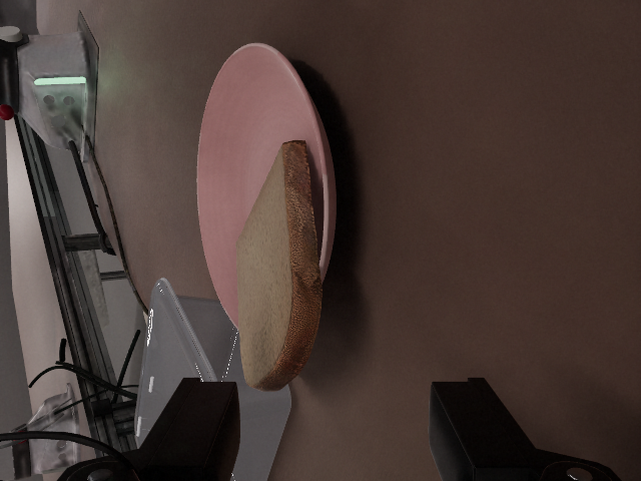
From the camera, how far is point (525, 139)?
23.4 cm

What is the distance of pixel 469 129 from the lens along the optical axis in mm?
259

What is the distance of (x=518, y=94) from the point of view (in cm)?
23.5

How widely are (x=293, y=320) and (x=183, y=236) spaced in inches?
13.09

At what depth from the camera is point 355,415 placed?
0.356 m

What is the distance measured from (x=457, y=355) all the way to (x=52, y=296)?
5.308 feet

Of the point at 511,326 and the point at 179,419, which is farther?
the point at 511,326

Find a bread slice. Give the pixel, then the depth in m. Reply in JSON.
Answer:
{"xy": [276, 291], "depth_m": 0.337}

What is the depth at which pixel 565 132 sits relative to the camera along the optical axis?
0.218 meters

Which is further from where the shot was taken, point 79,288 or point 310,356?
point 79,288

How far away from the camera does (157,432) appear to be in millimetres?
131

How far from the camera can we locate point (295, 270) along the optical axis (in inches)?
12.55

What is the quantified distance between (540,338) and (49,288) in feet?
5.656

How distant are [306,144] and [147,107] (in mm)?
386

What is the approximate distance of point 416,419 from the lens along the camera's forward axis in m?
0.306

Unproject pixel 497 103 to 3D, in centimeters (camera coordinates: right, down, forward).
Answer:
(7.4, -5.8, 24.4)

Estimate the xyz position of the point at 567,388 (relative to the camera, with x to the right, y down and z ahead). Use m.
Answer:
(0.096, 0.057, 0.225)

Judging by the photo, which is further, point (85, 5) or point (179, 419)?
point (85, 5)
